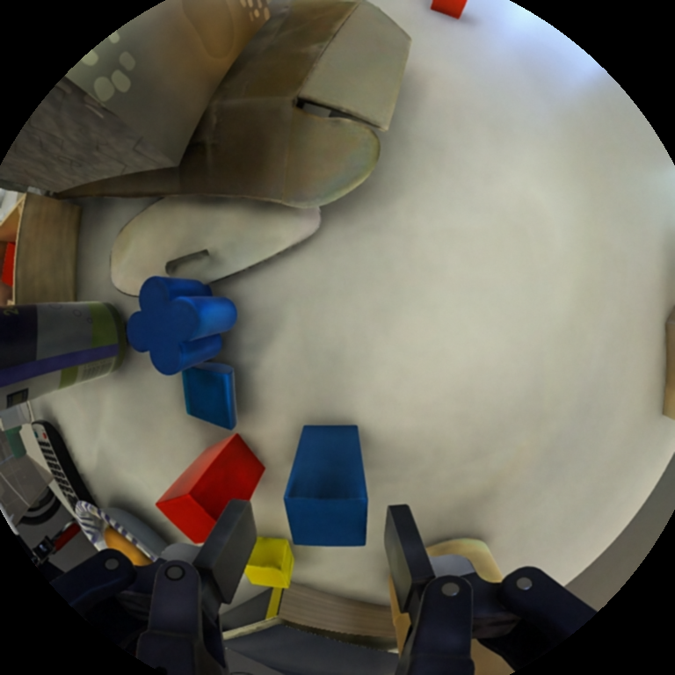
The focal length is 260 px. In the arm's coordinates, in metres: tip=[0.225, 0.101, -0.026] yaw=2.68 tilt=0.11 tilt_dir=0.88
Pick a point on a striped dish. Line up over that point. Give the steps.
Striped dish: pixel (131, 527)
Spot straight below the gripper: (327, 449)
Gap right in the image ≈ -0.176 m
Gap up in the image ≈ -0.106 m
Image right, in the arm's axes = (cos(yaw), sin(yaw)) = (cos(2.68), sin(2.68)) = (-0.895, 0.445)
Image up, in the arm's axes = (-sin(yaw), cos(yaw)) = (-0.445, -0.895)
Move = gap right * image right + gap up * image up = -0.176 * (-0.895, 0.445) + (-0.106) * (-0.445, -0.895) = (0.205, 0.017) m
Goal = tip + move = (0.225, 0.101) + (0.205, 0.017) = (0.430, 0.118) m
Length of the move = sqrt(0.205^2 + 0.017^2) = 0.206 m
Lined up before moving (within 0.02 m)? 0.206 >= 0.02, so no
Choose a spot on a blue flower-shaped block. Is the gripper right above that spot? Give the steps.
Blue flower-shaped block: pixel (173, 335)
Spot straight below the gripper: (327, 449)
Gap right in the image ≈ -0.060 m
Gap up in the image ≈ 0.069 m
Image right, in the arm's axes = (cos(yaw), sin(yaw)) = (cos(2.68), sin(2.68)) = (-0.895, 0.445)
Image up, in the arm's axes = (-sin(yaw), cos(yaw)) = (-0.445, -0.895)
Move = gap right * image right + gap up * image up = -0.060 * (-0.895, 0.445) + 0.069 * (-0.445, -0.895) = (0.023, -0.088) m
Goal = tip + move = (0.225, 0.101) + (0.023, -0.088) = (0.248, 0.013) m
Length of the move = sqrt(0.023^2 + (-0.088)^2) = 0.091 m
Lined up (within 0.02 m)? 0.091 >= 0.02, so no
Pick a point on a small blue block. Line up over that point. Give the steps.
Small blue block: pixel (214, 408)
Spot straight below the gripper: (327, 449)
Gap right in the image ≈ -0.056 m
Gap up in the image ≈ 0.030 m
Image right, in the arm's axes = (cos(yaw), sin(yaw)) = (cos(2.68), sin(2.68)) = (-0.895, 0.445)
Image up, in the arm's axes = (-sin(yaw), cos(yaw)) = (-0.445, -0.895)
Move = gap right * image right + gap up * image up = -0.056 * (-0.895, 0.445) + 0.030 * (-0.445, -0.895) = (0.037, -0.052) m
Goal = tip + move = (0.225, 0.101) + (0.037, -0.052) = (0.262, 0.049) m
Length of the move = sqrt(0.037^2 + (-0.052)^2) = 0.064 m
Lined up before moving (within 0.02 m)? 0.064 >= 0.02, so no
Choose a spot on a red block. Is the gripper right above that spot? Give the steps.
Red block: pixel (220, 480)
Spot straight below the gripper: (327, 449)
Gap right in the image ≈ -0.049 m
Gap up in the image ≈ 0.000 m
Image right, in the arm's axes = (cos(yaw), sin(yaw)) = (cos(2.68), sin(2.68)) = (-0.895, 0.445)
Image up, in the arm's axes = (-sin(yaw), cos(yaw)) = (-0.445, -0.895)
Move = gap right * image right + gap up * image up = -0.049 * (-0.895, 0.445) + 0.000 * (-0.445, -0.895) = (0.044, -0.022) m
Goal = tip + move = (0.225, 0.101) + (0.044, -0.022) = (0.269, 0.079) m
Length of the move = sqrt(0.044^2 + (-0.022)^2) = 0.049 m
Lined up (within 0.02 m)? 0.049 >= 0.02, so no
